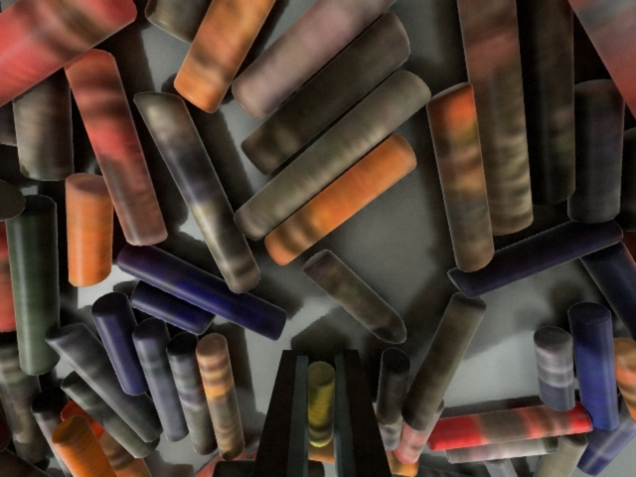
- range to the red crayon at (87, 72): 5 centimetres.
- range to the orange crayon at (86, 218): 6 centimetres.
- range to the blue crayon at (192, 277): 7 centimetres.
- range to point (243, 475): 9 centimetres.
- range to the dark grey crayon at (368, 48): 5 centimetres.
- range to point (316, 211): 6 centimetres.
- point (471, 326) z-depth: 7 centimetres.
